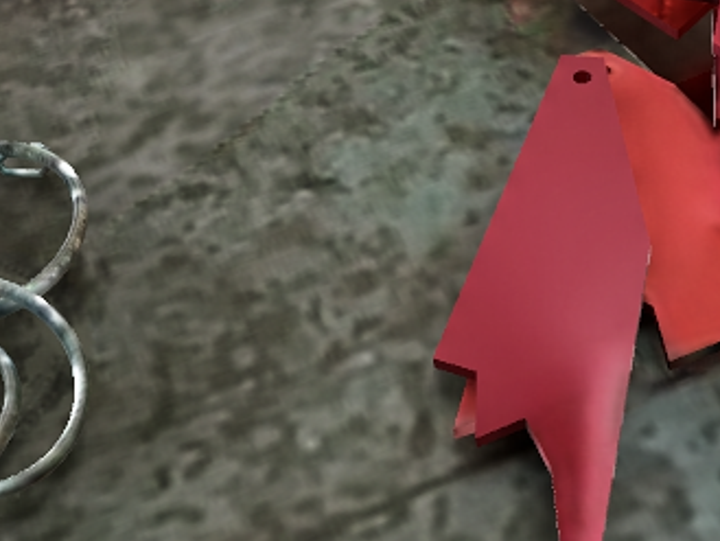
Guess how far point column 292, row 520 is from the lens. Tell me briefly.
The distance from the camera to point column 292, row 520 is 161 millimeters.
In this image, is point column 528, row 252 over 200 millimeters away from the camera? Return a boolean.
false
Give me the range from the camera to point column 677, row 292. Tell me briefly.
The camera is separated from point column 677, row 292 by 168 millimeters.
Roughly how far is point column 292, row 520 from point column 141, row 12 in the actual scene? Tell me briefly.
Point column 141, row 12 lies at a distance from point column 292, row 520 of about 86 millimeters.
